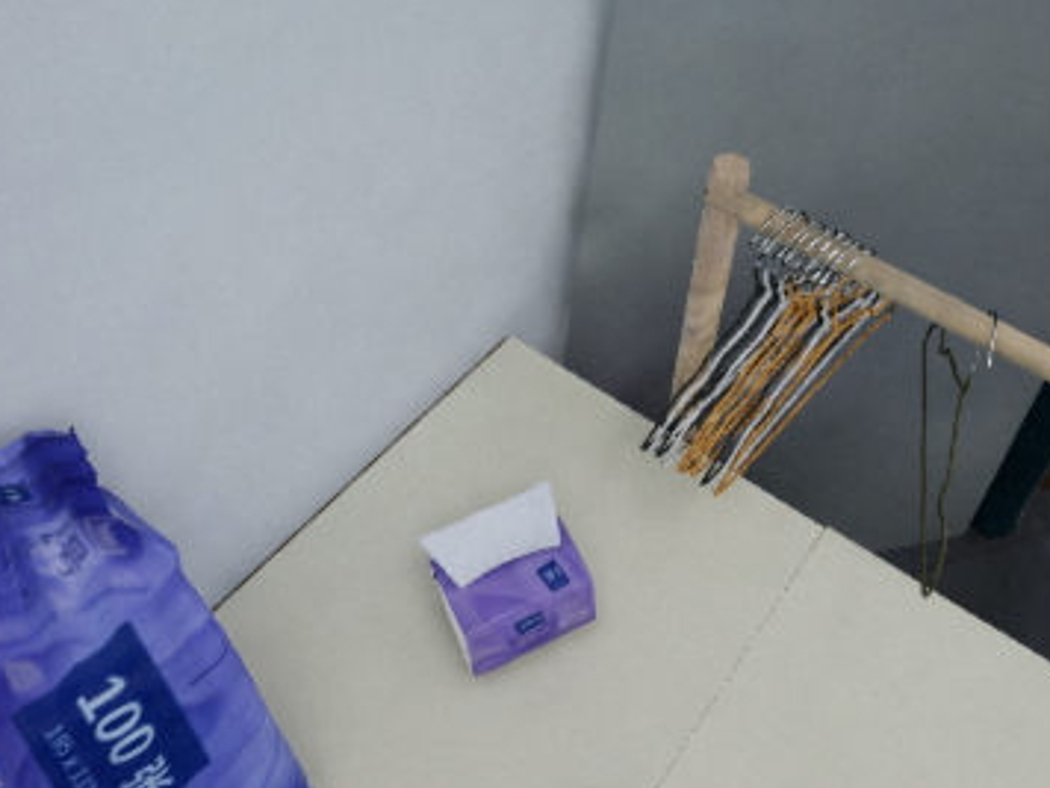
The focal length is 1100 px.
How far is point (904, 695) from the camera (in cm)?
98.1
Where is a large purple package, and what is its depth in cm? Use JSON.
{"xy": [63, 674], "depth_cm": 66.9}
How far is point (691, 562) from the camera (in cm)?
104.1
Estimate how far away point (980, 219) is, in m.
1.371
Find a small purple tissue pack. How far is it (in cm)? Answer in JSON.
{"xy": [541, 585], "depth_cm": 93.8}
